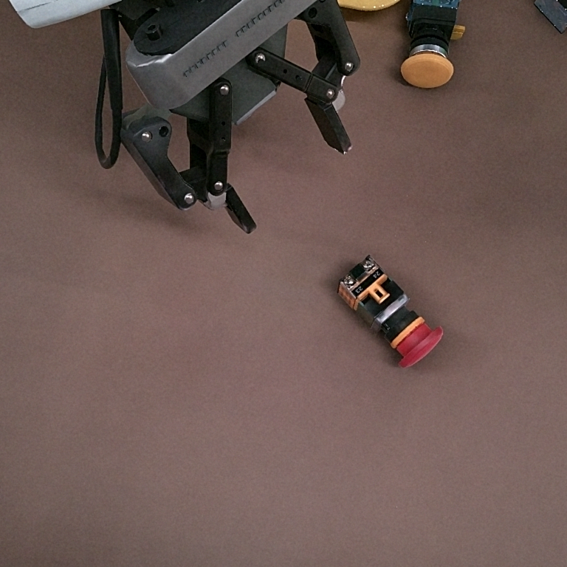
> Looking at this photo, would you say the point at <70, 379> is nearer to the camera than the point at <167, 71>?
no
> what is distance of the point at <477, 157> to the camera
about 61.2 cm
> Tell me how far into the scene the orange button at pixel <434, 45> sits, measured from the camera.
about 59.9 cm
> Range to the red button at pixel <368, 297>?
about 55.3 cm
